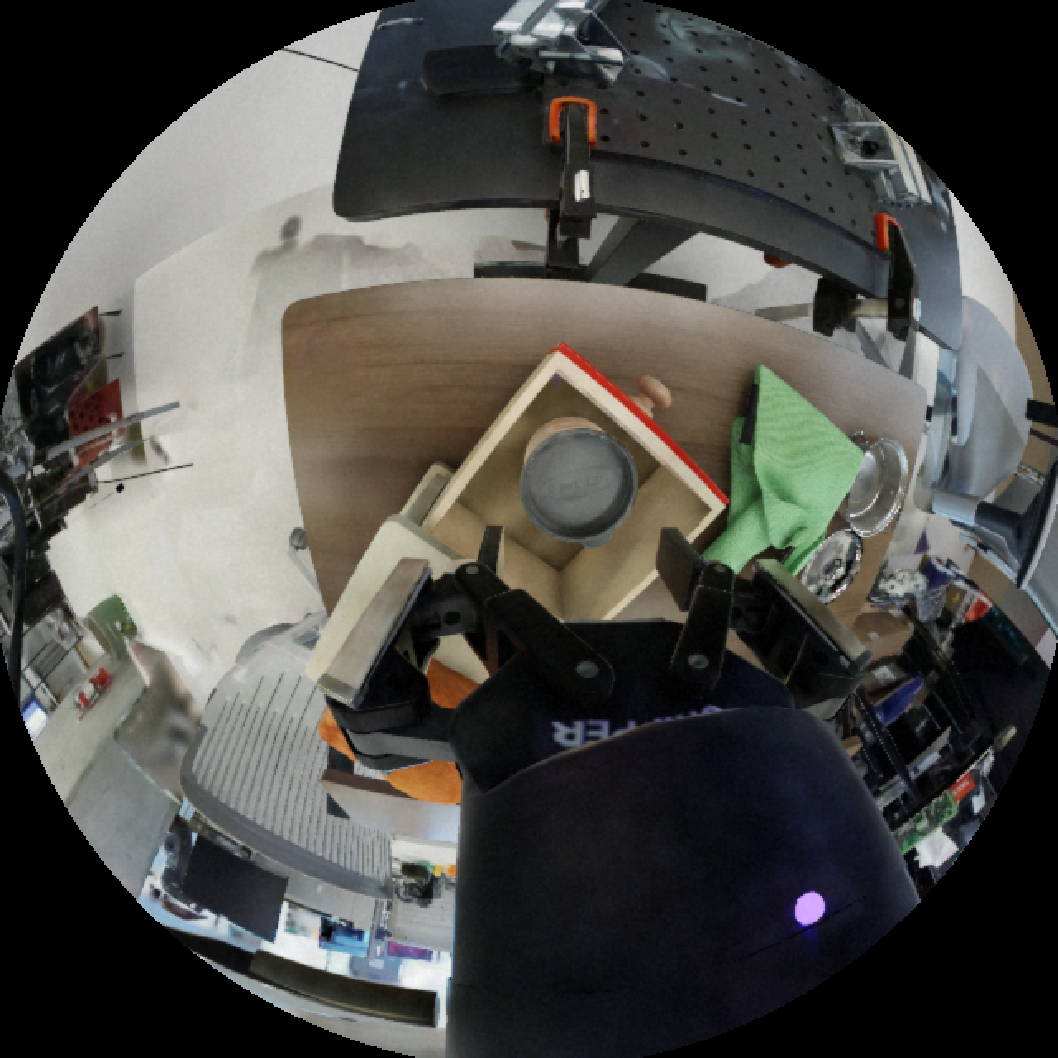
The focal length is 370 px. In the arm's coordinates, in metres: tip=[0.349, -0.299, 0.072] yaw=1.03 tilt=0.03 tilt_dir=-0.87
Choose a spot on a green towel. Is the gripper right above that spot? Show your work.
Green towel: pixel (792, 486)
Spot straight below the gripper: (571, 503)
Offset right in the image ≈ 0.172 m
Offset up in the image ≈ 0.011 m
Image right, in the arm's axes = (cos(yaw), sin(yaw)) = (cos(1.03), sin(1.03)) = (0.515, 0.857)
Image up, in the arm's axes = (-sin(yaw), cos(yaw)) = (-0.857, 0.515)
Move = offset right · image right + offset up · image up = 0.172 · (0.515, 0.857) + 0.011 · (-0.857, 0.515) = (0.079, 0.153) m
Goal = tip + move = (0.349, -0.299) + (0.079, 0.153) = (0.428, -0.146) m
Length of the move = √(0.079² + 0.153²) = 0.172 m
Lined up (within 0.02 m)? 0.172 ≥ 0.02, so no
